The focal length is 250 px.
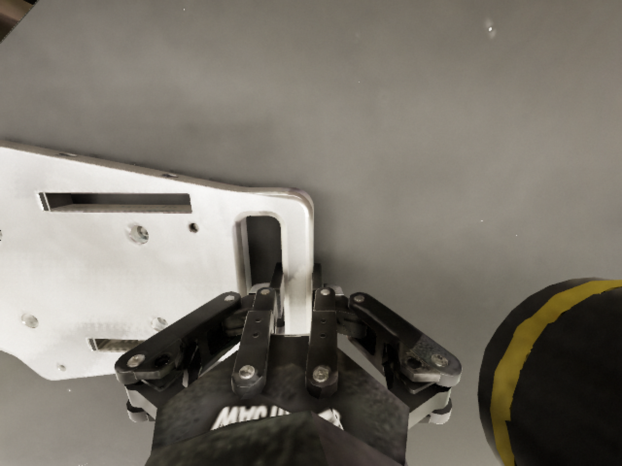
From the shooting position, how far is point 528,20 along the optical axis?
142 mm

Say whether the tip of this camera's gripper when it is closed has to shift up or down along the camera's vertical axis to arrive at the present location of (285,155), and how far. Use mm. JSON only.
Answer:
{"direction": "up", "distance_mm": 83}

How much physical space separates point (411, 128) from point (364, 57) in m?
0.051

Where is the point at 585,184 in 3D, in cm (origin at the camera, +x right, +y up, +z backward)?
(18.5, 3.2, -17.0)

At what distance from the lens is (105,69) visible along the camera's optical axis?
155 mm

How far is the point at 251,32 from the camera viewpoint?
0.147 meters

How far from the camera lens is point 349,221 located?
0.596 feet

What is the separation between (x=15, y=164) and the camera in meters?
0.152

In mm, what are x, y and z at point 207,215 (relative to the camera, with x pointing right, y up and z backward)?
(-64, 11, -157)

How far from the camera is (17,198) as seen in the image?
0.520 ft

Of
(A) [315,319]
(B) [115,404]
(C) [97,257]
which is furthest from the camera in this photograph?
(B) [115,404]

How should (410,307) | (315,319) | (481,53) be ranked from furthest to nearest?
(410,307)
(481,53)
(315,319)

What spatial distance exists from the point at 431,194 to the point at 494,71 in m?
0.078

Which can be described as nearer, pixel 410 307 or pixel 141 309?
pixel 141 309

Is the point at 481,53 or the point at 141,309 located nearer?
the point at 481,53

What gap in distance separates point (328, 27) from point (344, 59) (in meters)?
0.019

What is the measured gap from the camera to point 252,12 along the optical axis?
144 mm

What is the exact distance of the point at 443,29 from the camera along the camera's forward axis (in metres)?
0.145

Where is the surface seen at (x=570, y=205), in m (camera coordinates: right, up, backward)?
(0.180, 0.019, -0.174)

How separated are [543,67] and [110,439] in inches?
18.88

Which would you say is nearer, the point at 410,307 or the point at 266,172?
the point at 266,172

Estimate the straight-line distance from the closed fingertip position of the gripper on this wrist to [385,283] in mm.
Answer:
68

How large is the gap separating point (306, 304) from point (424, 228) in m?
0.100

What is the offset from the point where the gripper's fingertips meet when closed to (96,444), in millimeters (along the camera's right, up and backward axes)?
(-216, -190, -76)

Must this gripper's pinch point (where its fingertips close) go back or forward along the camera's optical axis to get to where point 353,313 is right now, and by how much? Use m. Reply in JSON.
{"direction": "back", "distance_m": 0.054}

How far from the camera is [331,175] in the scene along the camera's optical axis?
17.2 centimetres

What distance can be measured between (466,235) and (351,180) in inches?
3.71
